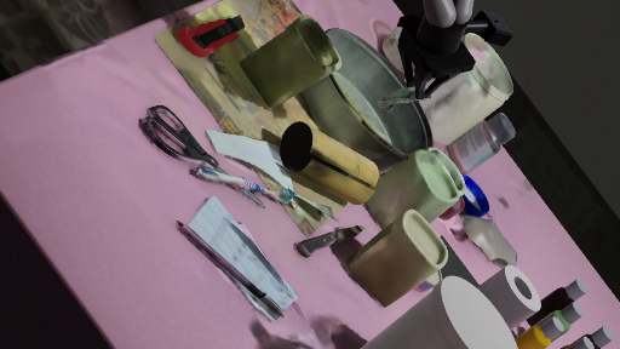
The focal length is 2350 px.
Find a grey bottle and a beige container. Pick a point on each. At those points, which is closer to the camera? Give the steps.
Grey bottle: pixel (477, 144), depth ≈ 354.4 cm
Beige container: pixel (399, 247), depth ≈ 303.6 cm
Comparison: 303.6 < 354.4
Answer: beige container
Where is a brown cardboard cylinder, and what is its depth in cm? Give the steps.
Location: (304, 139)
Edges: (281, 138), (374, 191)
Size in pixels = √((374 - 281)² + (191 - 138)²) = 107 px
Physical size ≈ 14.7 cm
Distance = focal length · physical size / size in pixels = 2350 · 14.7 / 107 = 322.9 cm
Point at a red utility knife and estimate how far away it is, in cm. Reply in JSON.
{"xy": [204, 35], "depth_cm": 310.1}
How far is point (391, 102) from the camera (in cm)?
311.0
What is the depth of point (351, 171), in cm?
312.1
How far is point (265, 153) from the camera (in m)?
3.068
